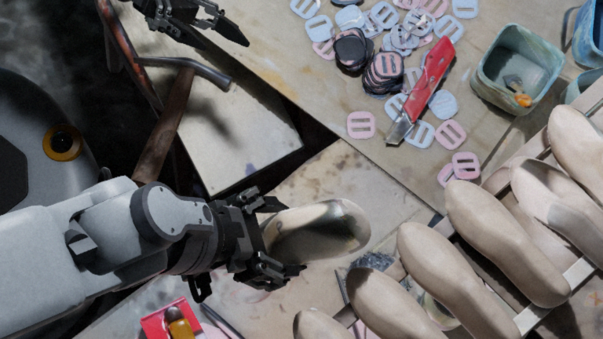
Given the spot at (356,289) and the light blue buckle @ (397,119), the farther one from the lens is the light blue buckle @ (397,119).
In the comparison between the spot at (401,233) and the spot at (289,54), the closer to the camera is the spot at (401,233).
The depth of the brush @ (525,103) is 4.8 feet.
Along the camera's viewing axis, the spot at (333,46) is 5.2 feet out.
